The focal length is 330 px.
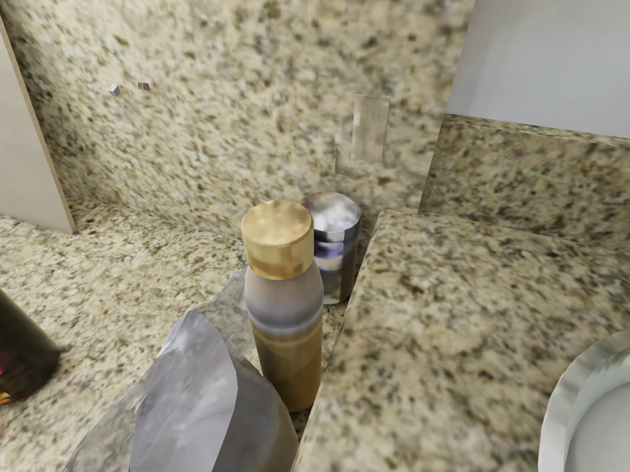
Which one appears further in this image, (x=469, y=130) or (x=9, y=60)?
(x=9, y=60)

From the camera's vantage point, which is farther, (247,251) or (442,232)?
(442,232)

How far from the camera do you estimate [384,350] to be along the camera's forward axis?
25.0 cm

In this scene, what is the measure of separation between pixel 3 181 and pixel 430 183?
601 mm

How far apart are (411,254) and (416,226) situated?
43mm

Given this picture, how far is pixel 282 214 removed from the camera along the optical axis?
0.196 meters

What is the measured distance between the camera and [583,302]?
0.282 m

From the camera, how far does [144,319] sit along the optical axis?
40.3cm

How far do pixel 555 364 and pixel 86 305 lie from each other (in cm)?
49.1

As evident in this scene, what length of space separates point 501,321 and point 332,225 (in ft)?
0.546

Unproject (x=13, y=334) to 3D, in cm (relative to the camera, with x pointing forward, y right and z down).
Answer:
(30.8, -27.7, 9.1)

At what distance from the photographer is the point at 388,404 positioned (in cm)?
22.2

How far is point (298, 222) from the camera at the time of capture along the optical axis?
19.1cm

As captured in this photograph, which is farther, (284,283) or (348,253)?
(348,253)

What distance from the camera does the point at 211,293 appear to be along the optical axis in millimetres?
431

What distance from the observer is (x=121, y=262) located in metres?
0.470

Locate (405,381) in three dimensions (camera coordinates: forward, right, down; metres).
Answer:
(0.233, 0.063, 0.102)

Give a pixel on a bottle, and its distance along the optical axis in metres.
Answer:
[285,362], 0.253 metres
